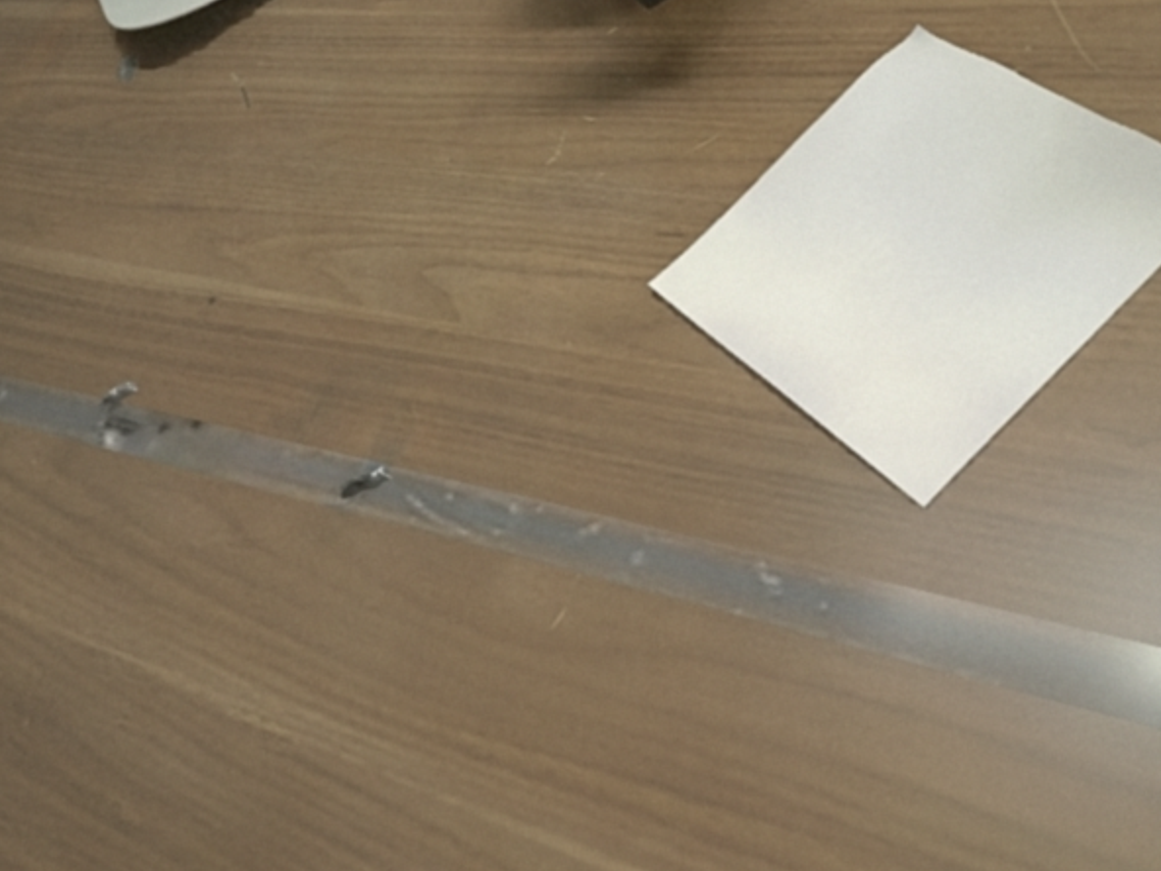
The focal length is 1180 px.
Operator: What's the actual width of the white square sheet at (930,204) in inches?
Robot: Maybe 6.1 inches.
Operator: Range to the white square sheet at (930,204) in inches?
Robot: It's roughly 17.3 inches from the lens.
